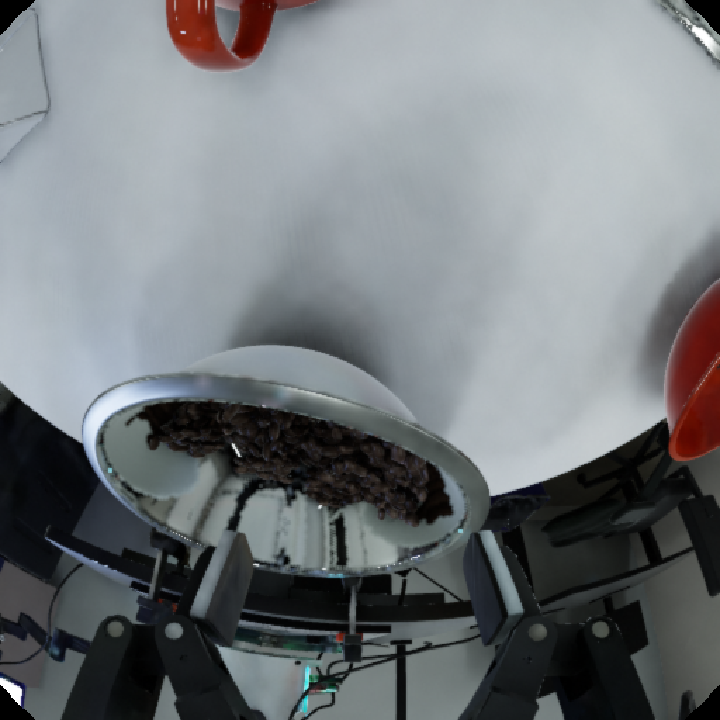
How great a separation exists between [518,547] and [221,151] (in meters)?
1.661

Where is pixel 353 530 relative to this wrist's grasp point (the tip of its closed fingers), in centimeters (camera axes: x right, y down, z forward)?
(-0.4, 5.6, 10.0)

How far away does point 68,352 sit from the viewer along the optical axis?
178 mm

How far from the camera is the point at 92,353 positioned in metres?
0.178

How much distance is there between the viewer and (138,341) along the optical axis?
17.1 cm

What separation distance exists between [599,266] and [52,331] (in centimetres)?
34.2

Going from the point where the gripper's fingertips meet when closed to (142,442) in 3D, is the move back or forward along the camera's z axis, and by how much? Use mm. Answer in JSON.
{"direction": "forward", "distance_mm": 39}

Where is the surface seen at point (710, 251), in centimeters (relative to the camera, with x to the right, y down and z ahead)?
(21.4, -6.6, 11.4)

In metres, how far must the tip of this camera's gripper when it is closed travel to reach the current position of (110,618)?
0.090

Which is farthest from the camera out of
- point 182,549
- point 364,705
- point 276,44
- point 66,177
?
point 364,705

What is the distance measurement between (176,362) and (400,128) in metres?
0.171

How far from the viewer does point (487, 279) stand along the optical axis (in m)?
0.143

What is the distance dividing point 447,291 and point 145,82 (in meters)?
0.168

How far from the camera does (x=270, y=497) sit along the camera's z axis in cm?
22.5

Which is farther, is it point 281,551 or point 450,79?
point 281,551

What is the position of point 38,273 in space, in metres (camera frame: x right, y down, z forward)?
(-0.204, -0.055, 0.137)

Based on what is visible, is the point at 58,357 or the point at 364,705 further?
the point at 364,705

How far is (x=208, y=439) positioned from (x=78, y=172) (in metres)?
0.165

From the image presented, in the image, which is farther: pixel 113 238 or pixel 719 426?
pixel 719 426

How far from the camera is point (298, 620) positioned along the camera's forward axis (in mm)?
277

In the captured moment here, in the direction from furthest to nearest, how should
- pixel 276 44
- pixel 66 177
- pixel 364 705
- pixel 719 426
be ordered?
pixel 364 705, pixel 719 426, pixel 66 177, pixel 276 44

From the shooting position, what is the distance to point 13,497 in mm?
616

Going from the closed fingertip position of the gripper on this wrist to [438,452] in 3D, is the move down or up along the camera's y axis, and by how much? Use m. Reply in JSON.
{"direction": "up", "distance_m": 0.035}

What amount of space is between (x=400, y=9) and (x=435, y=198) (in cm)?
8.1

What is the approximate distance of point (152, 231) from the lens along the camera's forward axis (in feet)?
0.423

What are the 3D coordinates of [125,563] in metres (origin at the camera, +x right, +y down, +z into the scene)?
(-0.255, 0.222, 0.253)

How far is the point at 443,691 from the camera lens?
0.956 metres
